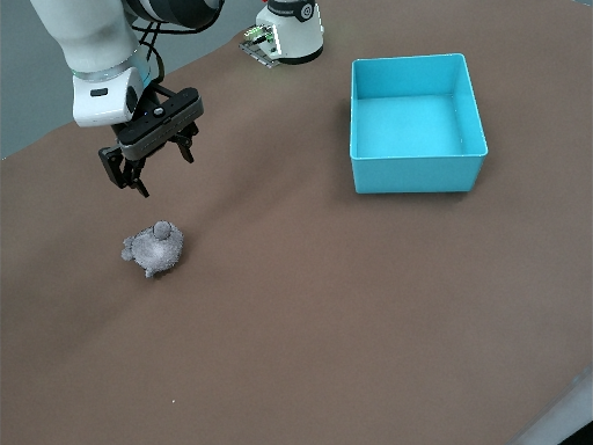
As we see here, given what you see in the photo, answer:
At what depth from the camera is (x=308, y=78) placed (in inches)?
45.71

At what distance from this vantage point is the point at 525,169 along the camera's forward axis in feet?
2.881

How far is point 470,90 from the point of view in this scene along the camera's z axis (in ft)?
2.919

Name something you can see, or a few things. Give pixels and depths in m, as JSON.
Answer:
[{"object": "blue container", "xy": [411, 141], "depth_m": 0.958}, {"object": "grey plush toy", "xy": [156, 247], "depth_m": 0.787}]

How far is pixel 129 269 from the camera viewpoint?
2.783 feet

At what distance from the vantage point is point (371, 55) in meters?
1.191

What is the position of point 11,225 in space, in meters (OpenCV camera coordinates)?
(-0.617, 0.006, 0.962)

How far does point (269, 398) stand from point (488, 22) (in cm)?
113.0

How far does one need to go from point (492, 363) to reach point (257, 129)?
701mm

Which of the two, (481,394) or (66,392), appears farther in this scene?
(66,392)

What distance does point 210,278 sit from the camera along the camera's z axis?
31.97 inches

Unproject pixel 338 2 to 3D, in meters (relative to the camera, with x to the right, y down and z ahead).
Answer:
(0.132, -0.686, 1.390)

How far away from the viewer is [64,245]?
90.7 centimetres

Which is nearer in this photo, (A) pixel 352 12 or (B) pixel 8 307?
(B) pixel 8 307

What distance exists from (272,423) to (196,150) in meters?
0.639

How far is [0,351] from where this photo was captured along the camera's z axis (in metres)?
0.773

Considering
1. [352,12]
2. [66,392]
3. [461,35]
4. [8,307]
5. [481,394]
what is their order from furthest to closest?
1. [352,12]
2. [461,35]
3. [8,307]
4. [66,392]
5. [481,394]

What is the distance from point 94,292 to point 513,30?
1197mm
